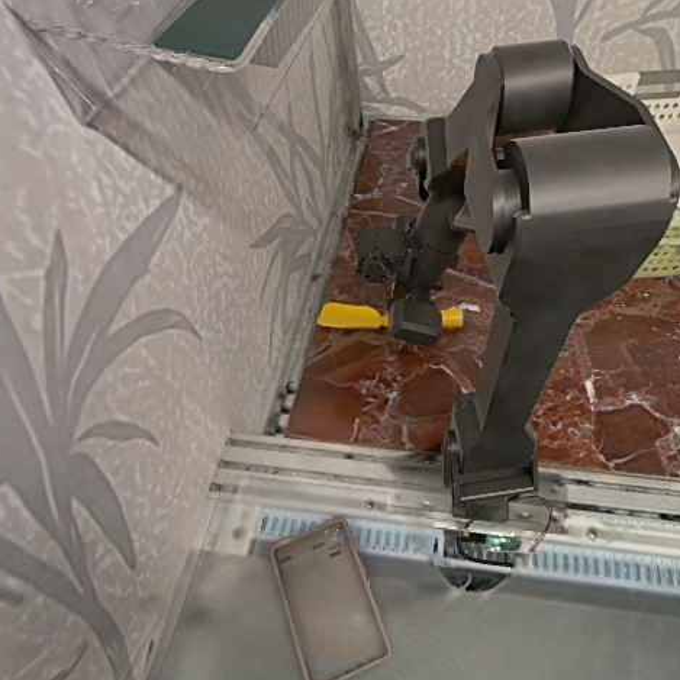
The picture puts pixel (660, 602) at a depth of 0.376 meters.
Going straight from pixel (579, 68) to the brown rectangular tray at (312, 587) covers 0.477 meters.
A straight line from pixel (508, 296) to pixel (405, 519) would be 0.345 meters long.
